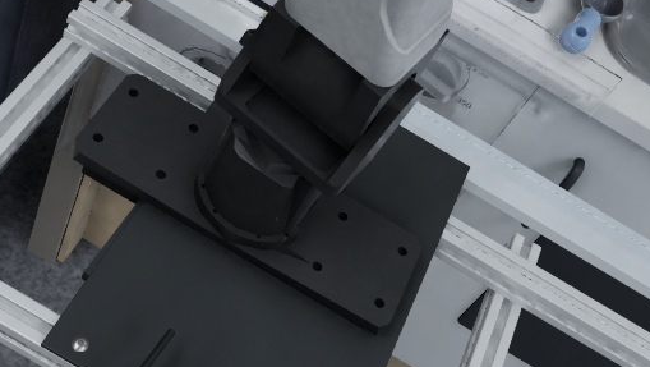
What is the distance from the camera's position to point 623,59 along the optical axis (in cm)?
81.0

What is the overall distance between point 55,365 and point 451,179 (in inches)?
10.87

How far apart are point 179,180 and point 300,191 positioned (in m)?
0.077

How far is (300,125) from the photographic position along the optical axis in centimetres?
54.4

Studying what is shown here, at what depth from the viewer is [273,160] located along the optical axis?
1.744ft

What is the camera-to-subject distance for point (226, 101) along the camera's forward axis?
0.531m

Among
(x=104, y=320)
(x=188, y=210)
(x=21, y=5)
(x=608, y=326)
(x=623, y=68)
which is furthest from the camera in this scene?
(x=21, y=5)

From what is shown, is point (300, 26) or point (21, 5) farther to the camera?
point (21, 5)

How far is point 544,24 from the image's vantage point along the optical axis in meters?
0.806

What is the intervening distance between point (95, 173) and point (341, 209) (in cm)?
14.2

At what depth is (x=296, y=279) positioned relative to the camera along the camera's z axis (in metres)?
0.574

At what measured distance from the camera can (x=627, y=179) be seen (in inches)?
32.82

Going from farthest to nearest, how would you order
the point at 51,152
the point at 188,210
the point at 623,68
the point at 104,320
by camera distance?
the point at 51,152 → the point at 623,68 → the point at 188,210 → the point at 104,320

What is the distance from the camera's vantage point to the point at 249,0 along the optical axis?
704mm

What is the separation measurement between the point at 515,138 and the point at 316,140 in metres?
0.345

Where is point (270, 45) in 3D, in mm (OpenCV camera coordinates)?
(-26, -66, 501)

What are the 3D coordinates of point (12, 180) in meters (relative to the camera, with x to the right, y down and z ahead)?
(-0.389, -0.003, 1.304)

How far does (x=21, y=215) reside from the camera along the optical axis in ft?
4.207

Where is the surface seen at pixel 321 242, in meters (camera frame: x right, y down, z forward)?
(-0.002, 0.033, 0.593)

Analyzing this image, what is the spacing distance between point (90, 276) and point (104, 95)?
484 millimetres

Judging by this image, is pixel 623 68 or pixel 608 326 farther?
pixel 623 68

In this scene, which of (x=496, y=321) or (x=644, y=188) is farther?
(x=644, y=188)

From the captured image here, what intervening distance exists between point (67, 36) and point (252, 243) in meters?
0.192
